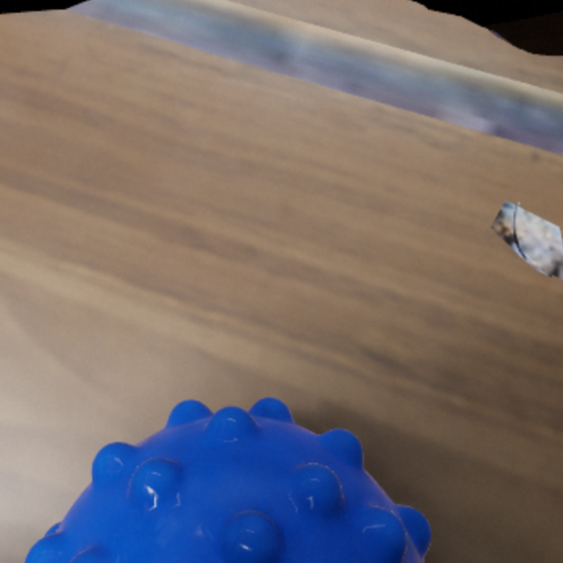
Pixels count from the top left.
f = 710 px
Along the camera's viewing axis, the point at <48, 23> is 180 millimeters out.
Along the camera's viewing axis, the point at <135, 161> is 168 millimeters out.
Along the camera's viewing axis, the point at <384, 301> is 161 millimeters out.
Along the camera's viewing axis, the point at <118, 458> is 106 millimeters out.
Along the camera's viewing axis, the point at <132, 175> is 167 millimeters out.
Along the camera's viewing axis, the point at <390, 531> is 98 millimeters out.
